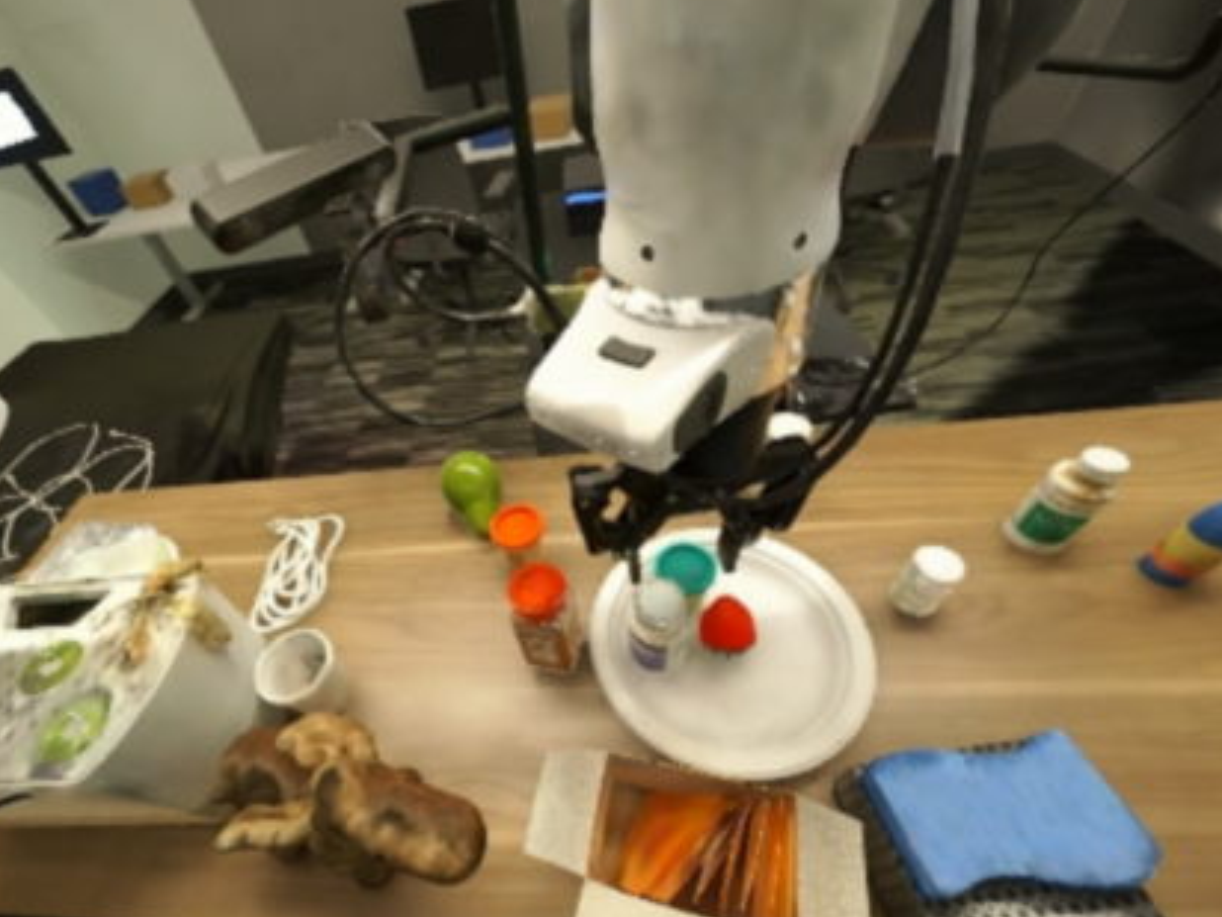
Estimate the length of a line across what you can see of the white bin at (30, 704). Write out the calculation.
Actual size ≈ 18.3 cm
Edges: (24, 582), (36, 824)
Apparent size = sqrt((36 - 24)^2 + (824 - 582)^2) = 242 px
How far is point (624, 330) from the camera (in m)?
0.197
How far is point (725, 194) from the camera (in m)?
0.155
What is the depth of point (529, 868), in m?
0.359
